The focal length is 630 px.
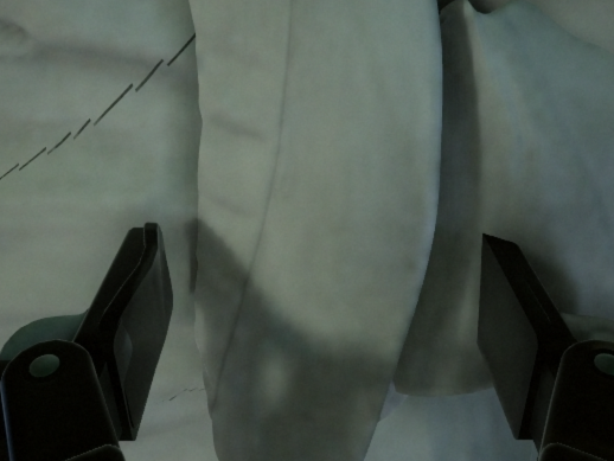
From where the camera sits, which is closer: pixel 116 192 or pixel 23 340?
pixel 23 340

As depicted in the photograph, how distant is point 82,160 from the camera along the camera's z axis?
0.14m

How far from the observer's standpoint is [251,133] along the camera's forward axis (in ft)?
0.38

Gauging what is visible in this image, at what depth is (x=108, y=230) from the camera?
0.459 feet

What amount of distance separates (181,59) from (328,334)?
60 millimetres

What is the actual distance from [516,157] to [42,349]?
0.09 meters

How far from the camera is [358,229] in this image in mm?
108

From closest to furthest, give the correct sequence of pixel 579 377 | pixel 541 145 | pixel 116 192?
1. pixel 579 377
2. pixel 541 145
3. pixel 116 192

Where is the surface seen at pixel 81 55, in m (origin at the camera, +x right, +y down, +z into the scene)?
(-0.048, -0.037, 0.130)

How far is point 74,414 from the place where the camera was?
0.08 meters

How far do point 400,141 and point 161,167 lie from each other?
5.9cm

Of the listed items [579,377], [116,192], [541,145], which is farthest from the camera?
[116,192]

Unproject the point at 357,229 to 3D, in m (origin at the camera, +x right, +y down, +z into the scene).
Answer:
(0.009, 0.000, 0.109)

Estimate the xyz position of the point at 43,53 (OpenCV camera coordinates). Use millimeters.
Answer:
(-57, -38, 134)

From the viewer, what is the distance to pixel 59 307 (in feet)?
0.49

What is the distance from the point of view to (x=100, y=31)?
120 mm

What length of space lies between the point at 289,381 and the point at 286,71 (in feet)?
0.19

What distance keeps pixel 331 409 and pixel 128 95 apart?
78 mm

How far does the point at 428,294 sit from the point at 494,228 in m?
0.02

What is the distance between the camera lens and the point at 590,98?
0.12m

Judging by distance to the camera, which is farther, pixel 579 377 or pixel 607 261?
pixel 607 261

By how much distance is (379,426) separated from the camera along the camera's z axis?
0.21 m
